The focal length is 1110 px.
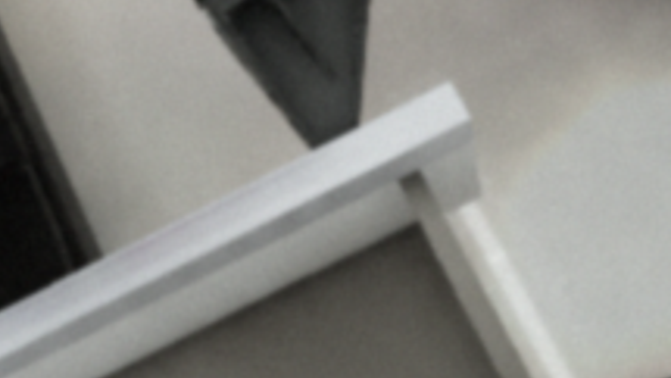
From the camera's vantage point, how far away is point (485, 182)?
1161 millimetres

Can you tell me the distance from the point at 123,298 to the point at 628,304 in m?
0.764

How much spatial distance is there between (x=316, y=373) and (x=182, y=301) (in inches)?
3.61

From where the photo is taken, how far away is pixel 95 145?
1.238 meters

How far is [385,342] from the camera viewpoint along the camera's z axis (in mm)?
561

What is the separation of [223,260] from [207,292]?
5.3cm

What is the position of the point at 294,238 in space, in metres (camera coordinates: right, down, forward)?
(-0.018, 0.022, 0.494)

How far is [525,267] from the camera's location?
1.138 m

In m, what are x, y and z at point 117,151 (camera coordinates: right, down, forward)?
(-0.245, -0.042, 1.232)

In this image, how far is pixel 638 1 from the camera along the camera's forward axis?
1.176m

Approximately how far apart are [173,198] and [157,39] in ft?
0.618

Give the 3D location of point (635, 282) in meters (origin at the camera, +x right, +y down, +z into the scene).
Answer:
(0.283, 0.088, 1.119)

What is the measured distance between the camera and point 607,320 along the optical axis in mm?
1116

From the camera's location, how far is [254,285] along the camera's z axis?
542 millimetres

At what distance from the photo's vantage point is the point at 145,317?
50.2cm

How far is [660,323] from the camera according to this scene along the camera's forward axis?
3.636 feet
